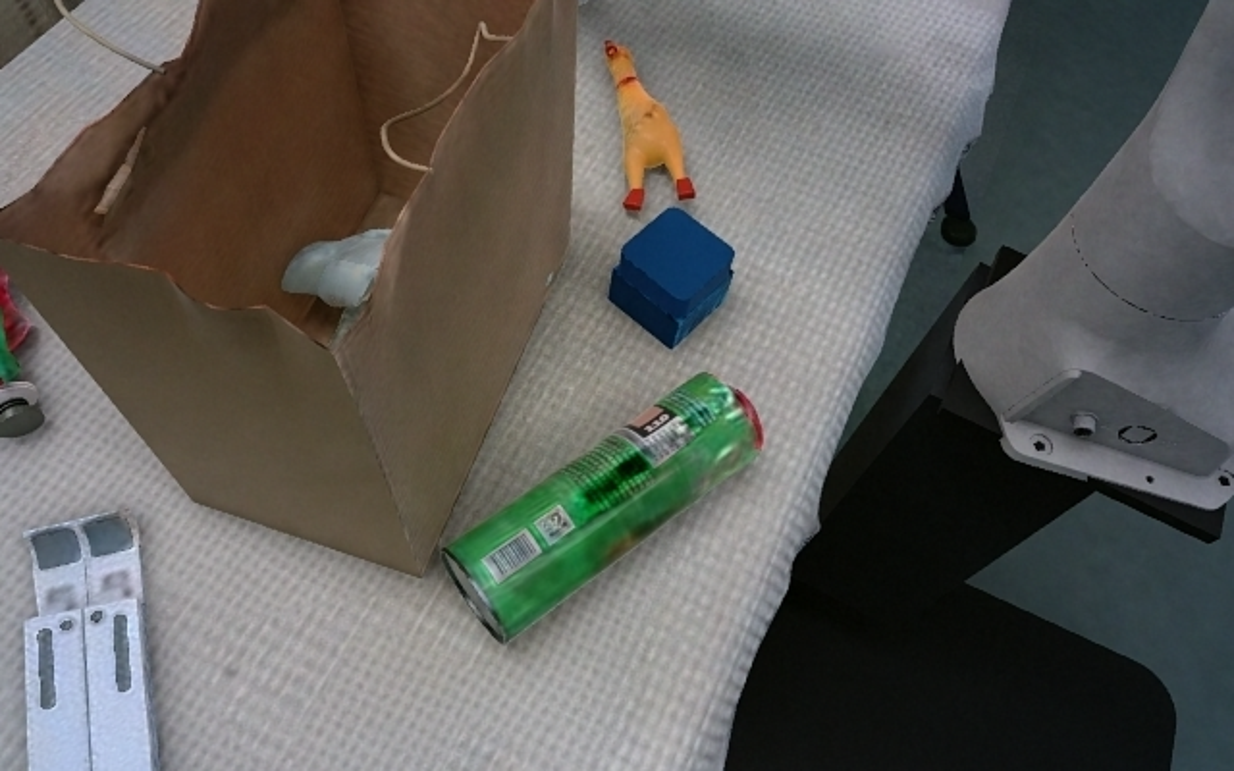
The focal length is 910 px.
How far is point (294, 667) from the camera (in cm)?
53.8
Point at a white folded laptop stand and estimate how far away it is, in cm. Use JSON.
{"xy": [91, 558], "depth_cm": 55.1}
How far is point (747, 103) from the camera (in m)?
0.799
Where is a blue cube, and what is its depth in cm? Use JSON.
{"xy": [664, 288], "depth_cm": 62.2}
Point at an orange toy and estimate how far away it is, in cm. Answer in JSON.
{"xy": [654, 141], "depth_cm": 72.5}
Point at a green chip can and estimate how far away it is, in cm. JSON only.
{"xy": [633, 480], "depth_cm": 54.4}
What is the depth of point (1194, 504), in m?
0.635
